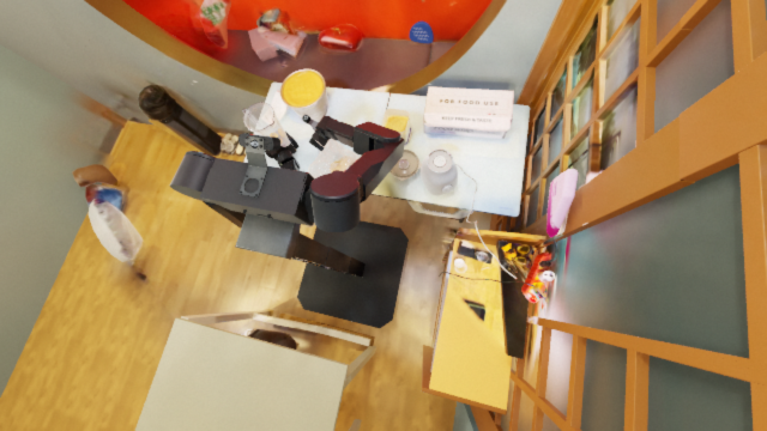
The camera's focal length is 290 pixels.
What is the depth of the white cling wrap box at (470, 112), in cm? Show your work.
True size ≈ 34.1 cm
Edges: (424, 110), (512, 115)
Apparent size = √((512 - 424)² + (115 - 110)²) = 88 px
Distance = focal length × true size / apparent size = 290 × 34.1 / 88 = 112.4 cm
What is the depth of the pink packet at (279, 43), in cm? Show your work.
True size ≈ 40.8 cm
Edges: (251, 43), (306, 43)
Apparent size = 306 - 251 = 55 px
Distance = focal length × true size / apparent size = 290 × 40.8 / 55 = 215.1 cm
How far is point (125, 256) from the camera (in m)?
2.17
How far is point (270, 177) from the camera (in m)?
0.71
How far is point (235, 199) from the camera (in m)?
0.71
